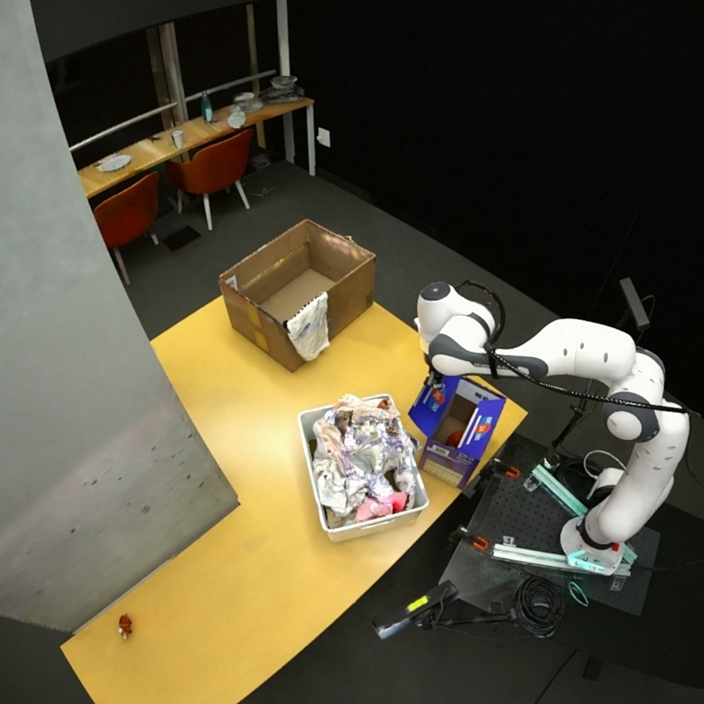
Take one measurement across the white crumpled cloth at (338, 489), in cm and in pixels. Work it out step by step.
Real size ~ 17.0 cm
Edges: (313, 471), (361, 507)
Size in the image = sqrt((361 - 313)**2 + (507 - 471)**2) = 60 px
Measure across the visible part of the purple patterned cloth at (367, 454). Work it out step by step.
Real size ~ 22.4 cm
Edges: (340, 443), (412, 473)
Size in the image = sqrt((412 - 340)**2 + (473 - 443)**2) = 78 px
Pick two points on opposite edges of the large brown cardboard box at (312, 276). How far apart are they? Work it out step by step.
Real size ~ 55.6 cm
Edges: (243, 336), (353, 241)
Size in the image = sqrt((353 - 243)**2 + (336 - 241)**2) = 145 px
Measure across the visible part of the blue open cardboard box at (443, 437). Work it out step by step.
Real size ~ 32.3 cm
Edges: (426, 472), (472, 380)
Size in the image = sqrt((472 - 426)**2 + (472 - 380)**2) = 103 px
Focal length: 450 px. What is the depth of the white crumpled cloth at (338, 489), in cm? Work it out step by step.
Depth = focal length * real size / size in the image = 450 * 17.0 / 60 = 127.5 cm
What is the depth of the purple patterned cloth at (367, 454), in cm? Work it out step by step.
Depth = focal length * real size / size in the image = 450 * 22.4 / 78 = 129.2 cm
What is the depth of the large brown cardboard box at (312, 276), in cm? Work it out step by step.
Depth = focal length * real size / size in the image = 450 * 55.6 / 145 = 172.6 cm
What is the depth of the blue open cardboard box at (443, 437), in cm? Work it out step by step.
Depth = focal length * real size / size in the image = 450 * 32.3 / 103 = 141.1 cm
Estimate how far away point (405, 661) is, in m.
1.568
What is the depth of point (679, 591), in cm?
108.9
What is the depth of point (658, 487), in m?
0.805
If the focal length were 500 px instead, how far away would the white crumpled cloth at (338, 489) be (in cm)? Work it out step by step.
Depth = focal length * real size / size in the image = 500 * 17.0 / 60 = 141.7 cm
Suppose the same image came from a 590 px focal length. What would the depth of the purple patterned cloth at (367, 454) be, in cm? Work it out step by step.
Depth = focal length * real size / size in the image = 590 * 22.4 / 78 = 169.4 cm
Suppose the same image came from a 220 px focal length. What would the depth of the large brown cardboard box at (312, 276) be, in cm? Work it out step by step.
Depth = focal length * real size / size in the image = 220 * 55.6 / 145 = 84.4 cm
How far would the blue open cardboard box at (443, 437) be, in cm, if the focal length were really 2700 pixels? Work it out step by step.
Depth = focal length * real size / size in the image = 2700 * 32.3 / 103 = 846.7 cm
